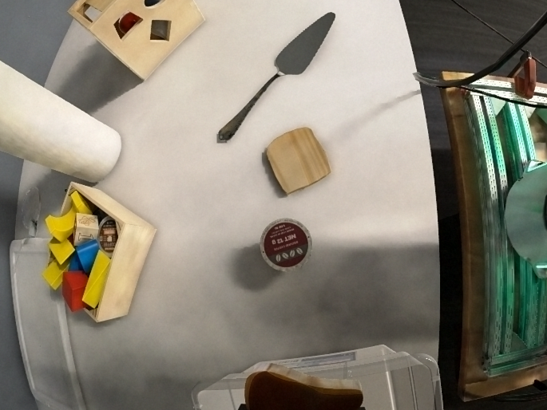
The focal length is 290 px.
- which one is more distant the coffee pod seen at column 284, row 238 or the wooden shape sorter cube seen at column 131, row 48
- I think the wooden shape sorter cube.
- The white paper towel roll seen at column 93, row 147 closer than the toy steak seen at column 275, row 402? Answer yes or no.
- no
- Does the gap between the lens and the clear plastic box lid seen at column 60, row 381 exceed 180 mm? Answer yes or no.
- yes
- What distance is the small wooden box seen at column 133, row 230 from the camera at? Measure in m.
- I'd estimate 0.31 m.
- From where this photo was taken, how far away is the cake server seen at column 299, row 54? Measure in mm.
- Close to 339 mm.
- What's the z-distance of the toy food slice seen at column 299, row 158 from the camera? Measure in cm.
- 31 cm or so.
